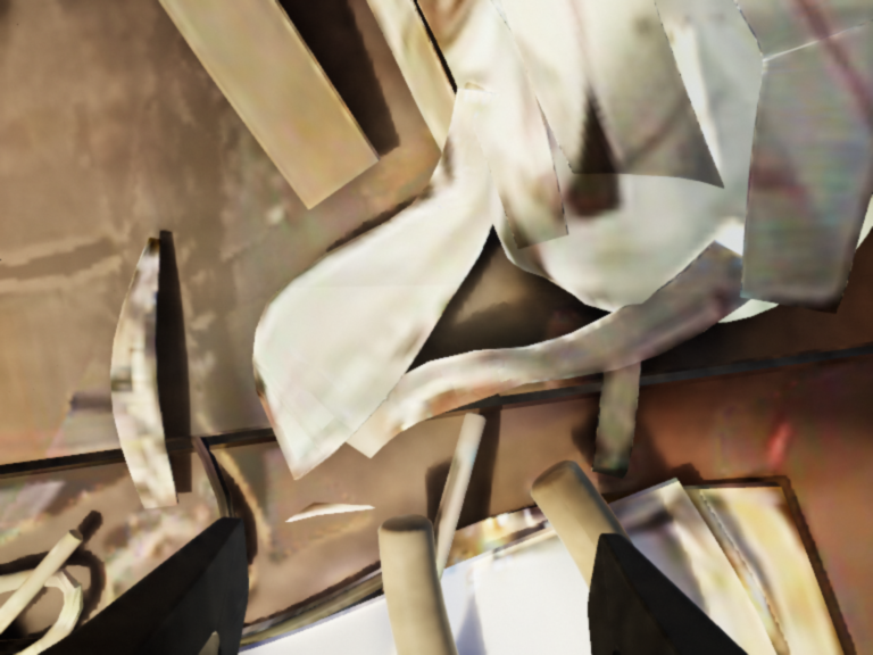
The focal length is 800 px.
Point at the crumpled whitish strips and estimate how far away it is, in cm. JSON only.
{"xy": [678, 179], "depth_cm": 15.8}
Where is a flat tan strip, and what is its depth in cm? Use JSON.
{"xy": [290, 77], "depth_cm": 16.8}
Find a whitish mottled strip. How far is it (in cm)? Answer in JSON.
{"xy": [142, 412], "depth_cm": 18.7}
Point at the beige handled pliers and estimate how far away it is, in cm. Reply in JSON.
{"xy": [427, 628], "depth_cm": 16.9}
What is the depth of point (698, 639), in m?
0.08
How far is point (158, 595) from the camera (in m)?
0.08
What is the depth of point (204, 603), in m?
0.09
